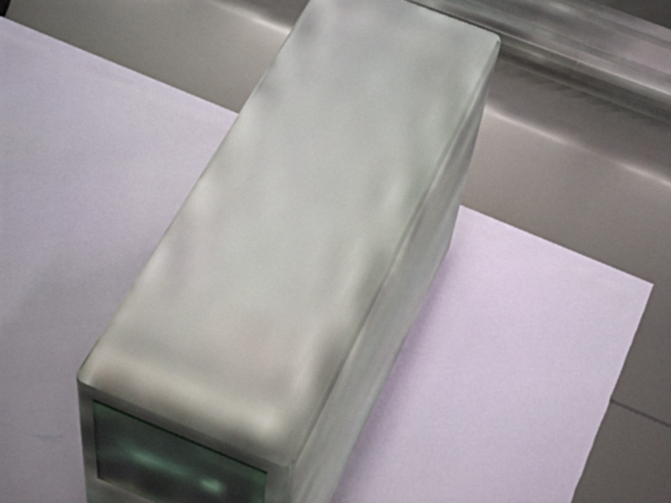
What's the distance between the grey-green box @ [334, 129] and point [65, 89]? (in inches)
9.5
Estimate the camera's range to the grey-green box @ [334, 129]. (in inches)
25.1
How far back from the lens is point [496, 412]? (in inches)
29.6
Which is the closer of the two, point [433, 141] or point [82, 76]?
point [433, 141]
Along the viewing direction, how far away is point [433, 156]? (in inches)
25.0
how far away is point [177, 270] from the camera in this shot
(in inches)
23.5
How far is point [496, 412] from point [433, 141]? (in inches)
6.5
How far off is point [65, 89] from whoever took this picture? (in inches)
32.8
